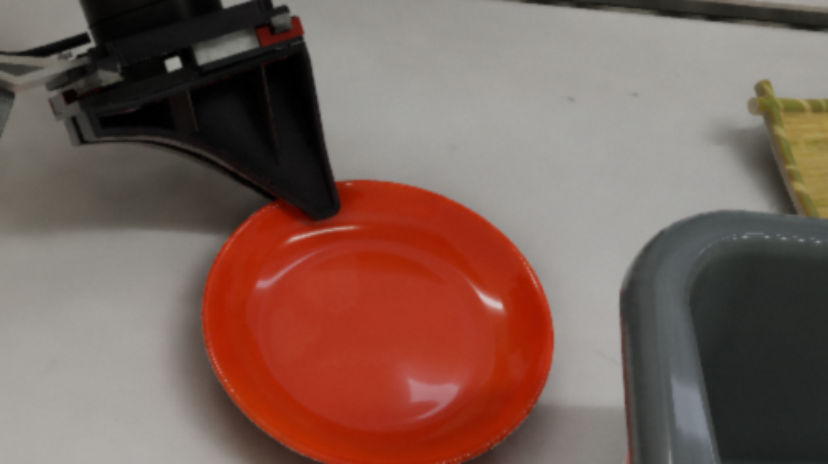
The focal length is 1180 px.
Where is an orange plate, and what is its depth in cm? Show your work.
Position in the image: (410, 324)
Opposite edges: (201, 327), (553, 327)
Size in the image = 553 - 201 = 352 px
Real size ~ 15.3 cm
Distance = focal length * real size / size in the image = 1180 * 15.3 / 352 = 51.3 cm
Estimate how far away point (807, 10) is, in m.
0.726
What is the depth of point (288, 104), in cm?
53.2
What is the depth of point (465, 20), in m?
0.676
